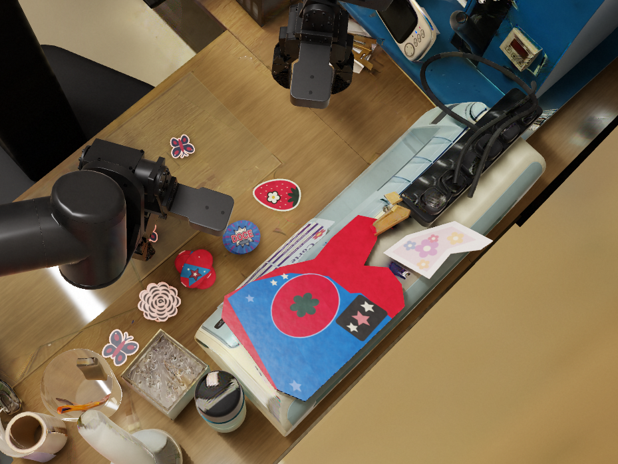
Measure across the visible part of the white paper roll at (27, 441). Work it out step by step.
Physical size: about 5.7 cm
Edges: (24, 458), (33, 412)
Size in the image = sqrt((33 - 24)^2 + (458 - 412)^2) = 47 px
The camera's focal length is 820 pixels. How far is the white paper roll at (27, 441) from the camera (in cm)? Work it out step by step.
Depth = focal length * physical size / size in the image = 820 * 5.7 / 47 = 99.4 cm
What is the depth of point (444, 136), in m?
1.122
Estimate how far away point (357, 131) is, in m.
1.279
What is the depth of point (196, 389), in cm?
92.7
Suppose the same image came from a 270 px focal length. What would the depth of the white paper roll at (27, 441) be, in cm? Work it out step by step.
Depth = focal length * physical size / size in the image = 270 * 5.7 / 47 = 32.7 cm
